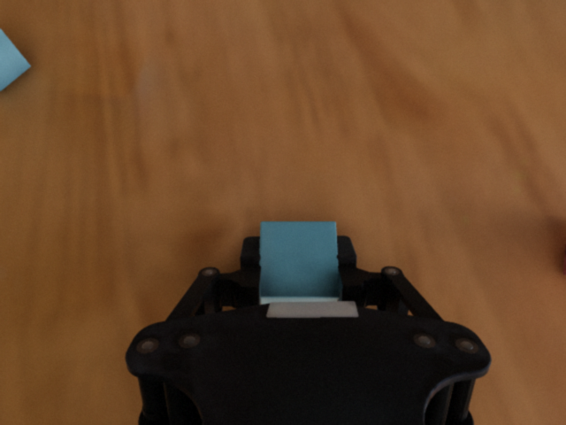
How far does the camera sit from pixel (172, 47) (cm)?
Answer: Close to 23.3 cm.
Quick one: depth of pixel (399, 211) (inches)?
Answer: Roughly 7.6 in.
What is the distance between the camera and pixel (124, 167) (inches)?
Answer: Close to 7.9 in.
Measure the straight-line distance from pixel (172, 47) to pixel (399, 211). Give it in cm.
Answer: ~16.4 cm
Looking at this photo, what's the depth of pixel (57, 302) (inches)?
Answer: Estimated at 6.9 in.
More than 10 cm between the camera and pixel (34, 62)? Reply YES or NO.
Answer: YES
